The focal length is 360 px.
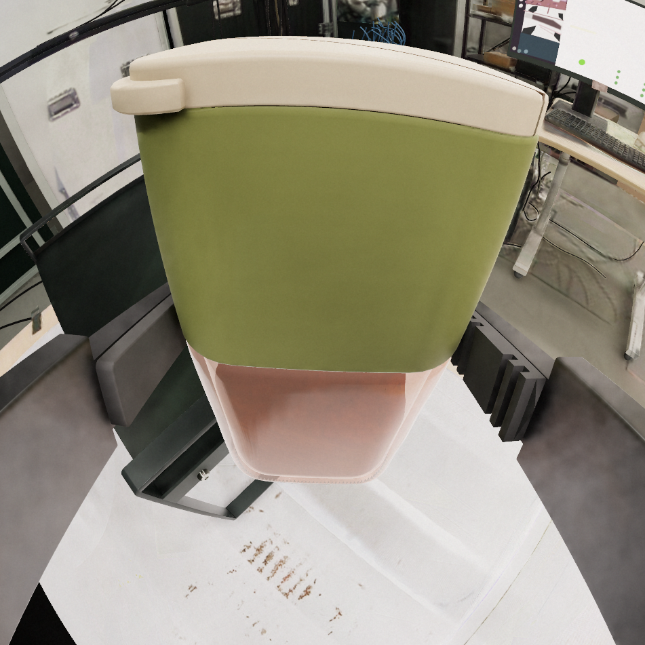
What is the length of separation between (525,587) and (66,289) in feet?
1.638

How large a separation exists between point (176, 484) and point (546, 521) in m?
0.326

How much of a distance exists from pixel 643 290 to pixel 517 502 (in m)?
1.454

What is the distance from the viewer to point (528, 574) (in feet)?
0.764

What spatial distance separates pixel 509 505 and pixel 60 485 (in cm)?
35.6

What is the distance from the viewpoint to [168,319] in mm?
65

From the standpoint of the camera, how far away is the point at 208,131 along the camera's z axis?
0.111 ft

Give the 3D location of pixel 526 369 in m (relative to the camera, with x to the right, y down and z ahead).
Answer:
(0.032, 0.007, 0.049)

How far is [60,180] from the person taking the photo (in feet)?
4.079

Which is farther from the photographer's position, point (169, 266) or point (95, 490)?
point (95, 490)

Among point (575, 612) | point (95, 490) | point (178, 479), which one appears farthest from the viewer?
point (95, 490)

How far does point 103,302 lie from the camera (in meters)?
0.252

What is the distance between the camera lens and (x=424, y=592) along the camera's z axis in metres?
0.240

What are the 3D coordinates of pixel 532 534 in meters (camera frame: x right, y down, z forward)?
(0.197, 0.201, 0.255)

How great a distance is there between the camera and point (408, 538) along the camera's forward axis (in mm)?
271

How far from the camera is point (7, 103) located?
2.751 ft
